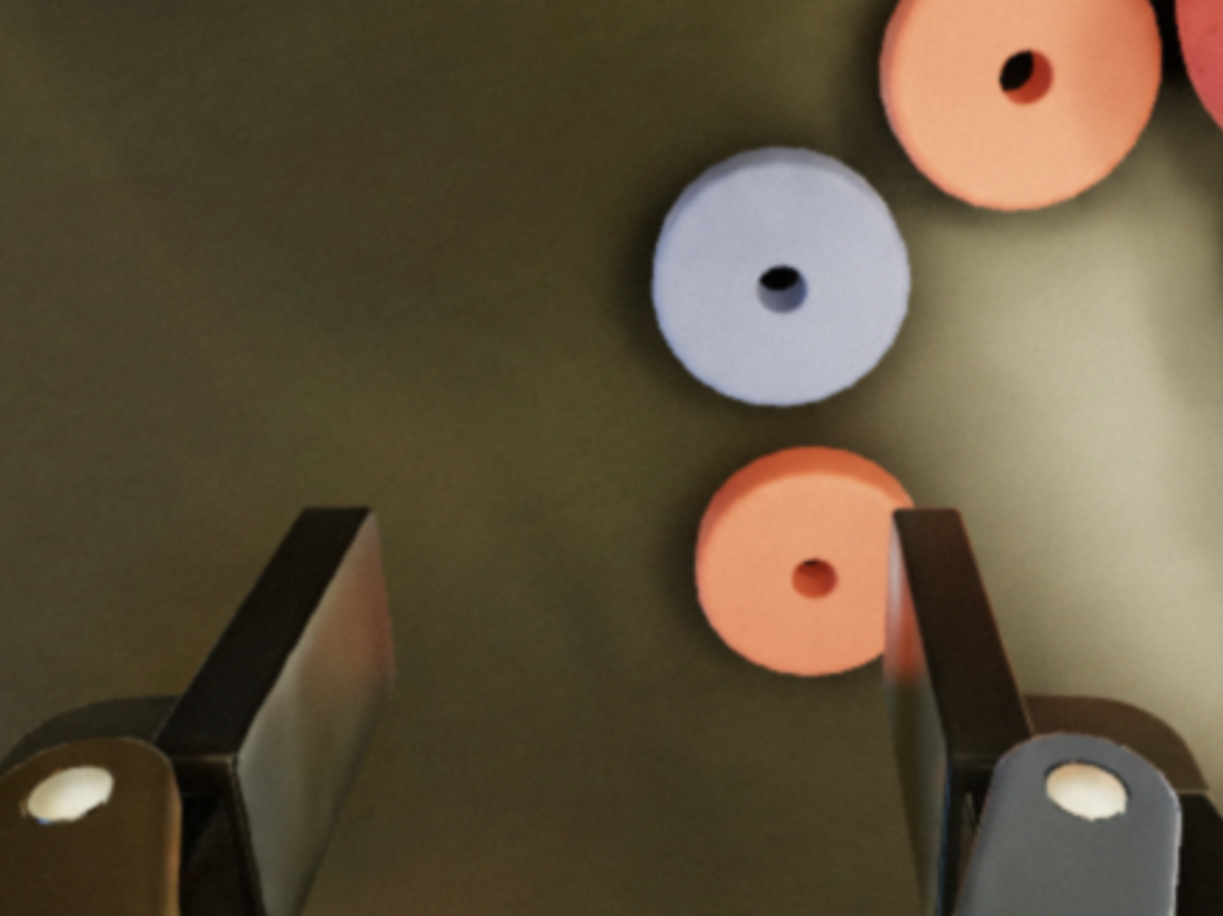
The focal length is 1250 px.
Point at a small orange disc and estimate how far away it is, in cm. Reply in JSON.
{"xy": [738, 532], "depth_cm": 19.3}
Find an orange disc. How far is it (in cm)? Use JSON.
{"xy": [1003, 160], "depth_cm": 17.2}
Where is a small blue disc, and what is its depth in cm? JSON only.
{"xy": [719, 238], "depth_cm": 17.6}
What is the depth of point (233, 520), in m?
0.20
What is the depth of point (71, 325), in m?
0.19
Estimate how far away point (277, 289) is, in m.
0.19
